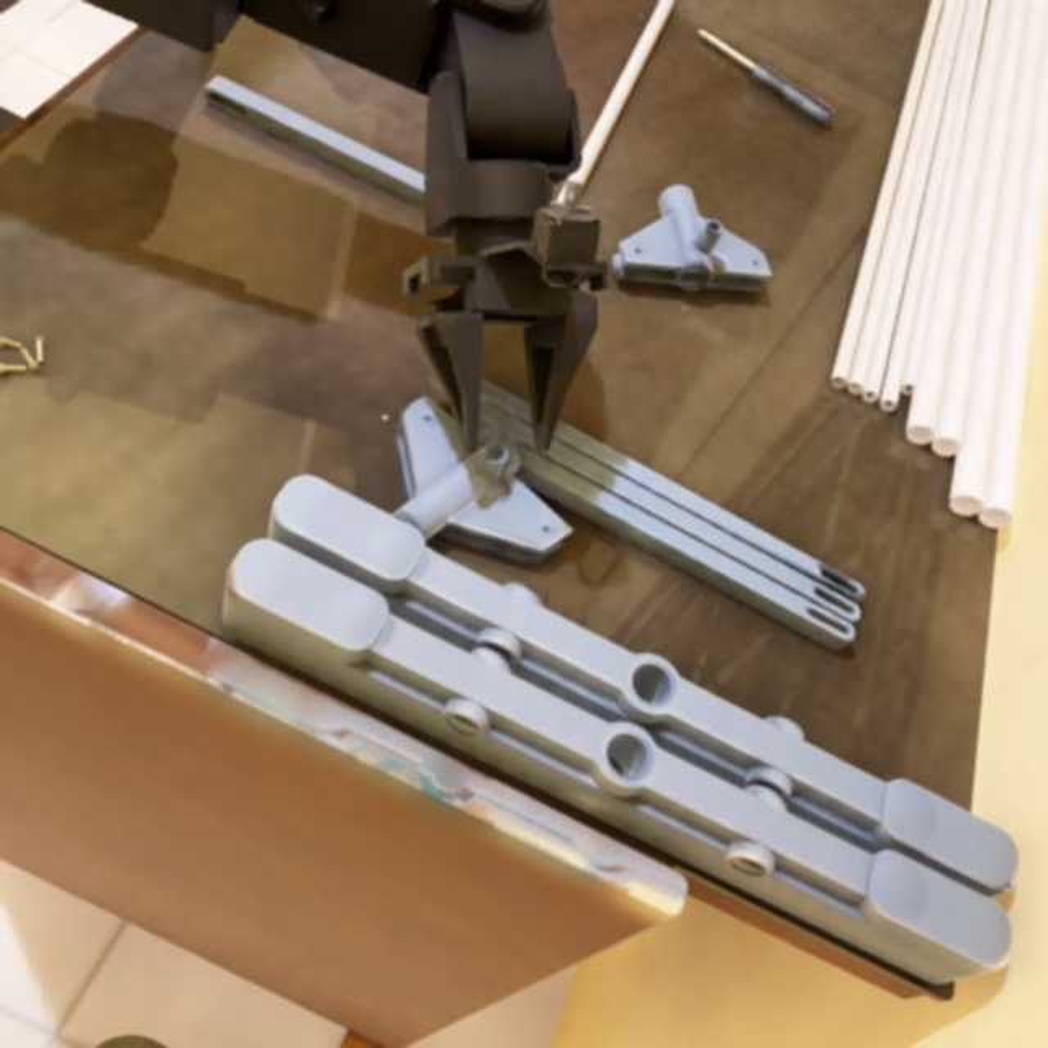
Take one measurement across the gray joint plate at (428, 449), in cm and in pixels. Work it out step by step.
Actual size ≈ 11.3 cm
Opposite edges: (398, 451), (561, 545)
Size in the image = √((561 - 398)² + (545 - 451)²) = 188 px
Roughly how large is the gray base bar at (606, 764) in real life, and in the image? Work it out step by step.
Actual size ≈ 42.6 cm
Opposite edges: (227, 576), (1006, 962)
Size in the image = √((1006 - 227)² + (962 - 576)²) = 869 px
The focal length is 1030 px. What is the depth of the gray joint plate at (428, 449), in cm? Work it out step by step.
Distance from the camera = focal length × actual size / size in the image = 1030 × 11.3 / 188 = 61.9 cm
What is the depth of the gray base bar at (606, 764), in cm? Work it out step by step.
Distance from the camera = focal length × actual size / size in the image = 1030 × 42.6 / 869 = 50.5 cm
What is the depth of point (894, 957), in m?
0.532
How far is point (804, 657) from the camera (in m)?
0.626
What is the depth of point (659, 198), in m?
0.786
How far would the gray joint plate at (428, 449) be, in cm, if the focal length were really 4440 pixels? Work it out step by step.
Distance from the camera = focal length × actual size / size in the image = 4440 × 11.3 / 188 = 266.9 cm
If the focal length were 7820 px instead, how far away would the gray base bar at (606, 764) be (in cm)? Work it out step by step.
Distance from the camera = focal length × actual size / size in the image = 7820 × 42.6 / 869 = 383.4 cm
